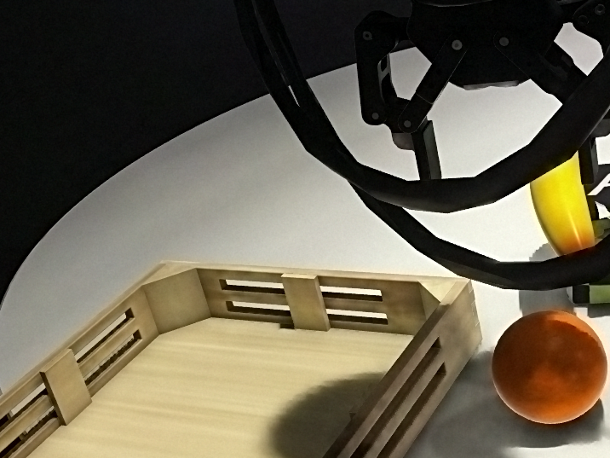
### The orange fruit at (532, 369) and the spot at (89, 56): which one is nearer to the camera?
orange fruit at (532, 369)

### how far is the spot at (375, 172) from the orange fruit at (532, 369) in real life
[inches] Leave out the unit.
18.3

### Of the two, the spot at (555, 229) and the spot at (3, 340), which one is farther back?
spot at (3, 340)

